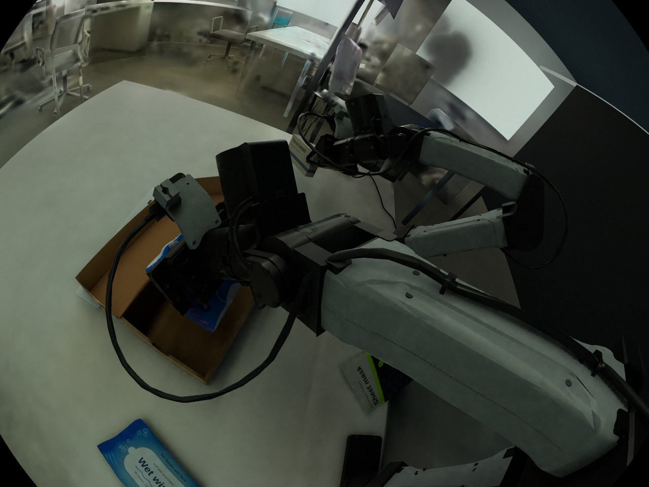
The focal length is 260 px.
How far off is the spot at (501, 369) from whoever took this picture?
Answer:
84 mm
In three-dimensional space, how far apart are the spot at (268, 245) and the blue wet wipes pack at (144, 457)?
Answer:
376 mm
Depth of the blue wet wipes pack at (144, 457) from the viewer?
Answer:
213 mm
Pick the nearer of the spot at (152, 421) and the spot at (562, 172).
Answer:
the spot at (152, 421)
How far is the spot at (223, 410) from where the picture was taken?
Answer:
329 mm
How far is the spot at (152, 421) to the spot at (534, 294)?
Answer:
1279 mm
